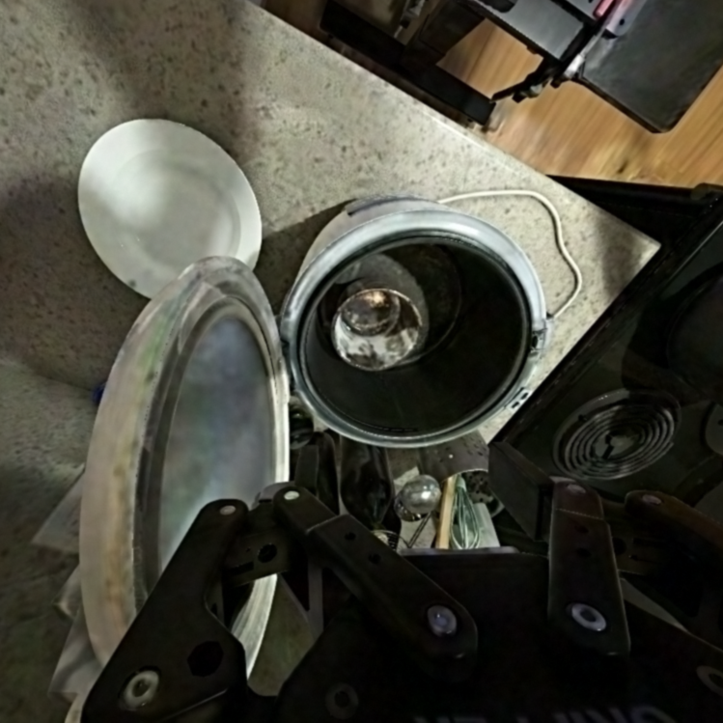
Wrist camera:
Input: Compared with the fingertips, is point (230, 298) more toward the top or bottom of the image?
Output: Top
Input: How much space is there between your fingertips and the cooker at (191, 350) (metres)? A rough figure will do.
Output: 0.11 m
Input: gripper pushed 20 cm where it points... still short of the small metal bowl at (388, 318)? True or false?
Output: True
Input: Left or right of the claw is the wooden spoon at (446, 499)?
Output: Right
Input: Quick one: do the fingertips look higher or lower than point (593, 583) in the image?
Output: Higher
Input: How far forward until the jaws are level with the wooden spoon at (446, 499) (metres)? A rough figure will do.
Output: 0.31 m
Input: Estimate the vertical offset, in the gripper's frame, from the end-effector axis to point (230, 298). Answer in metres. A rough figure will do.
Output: Up: 0.07 m
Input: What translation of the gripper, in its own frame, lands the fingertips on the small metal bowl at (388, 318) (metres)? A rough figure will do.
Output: Right: 0.05 m, then up: 0.04 m, then forward: 0.33 m
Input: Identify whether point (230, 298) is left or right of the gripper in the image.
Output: Left
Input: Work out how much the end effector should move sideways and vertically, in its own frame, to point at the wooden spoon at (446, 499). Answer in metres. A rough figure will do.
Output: Right: 0.14 m, then down: 0.22 m
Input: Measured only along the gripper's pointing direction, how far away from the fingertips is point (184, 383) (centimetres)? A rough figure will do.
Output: 2 cm
